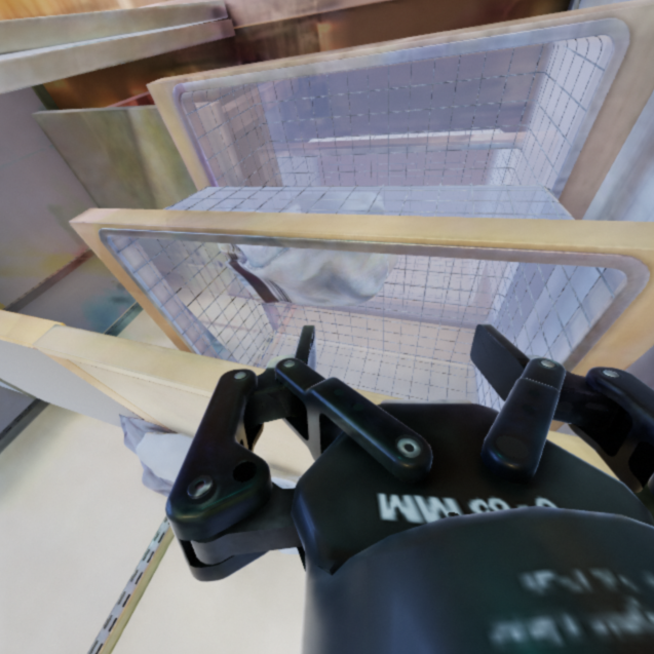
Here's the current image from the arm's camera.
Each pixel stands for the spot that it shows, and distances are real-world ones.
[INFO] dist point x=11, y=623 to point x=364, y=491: 91.7 centimetres
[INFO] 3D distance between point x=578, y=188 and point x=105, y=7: 147.3 centimetres
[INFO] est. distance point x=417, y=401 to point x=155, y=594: 73.7 centimetres
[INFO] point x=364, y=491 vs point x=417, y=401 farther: point x=417, y=401
